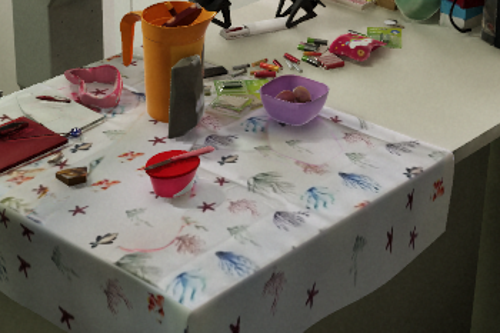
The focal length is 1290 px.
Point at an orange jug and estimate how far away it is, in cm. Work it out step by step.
Location: (162, 23)
Edges: (147, 114), (172, 0)
Span in the image = sqrt((172 - 147)^2 + (114 - 0)^2) = 117 px
True span ≈ 24.6 cm
Depth = focal length * true span / span in the image = 1290 * 24.6 / 117 = 271.2 cm
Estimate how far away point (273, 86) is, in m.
2.767
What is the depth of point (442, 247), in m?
3.450
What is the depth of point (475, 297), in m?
3.691
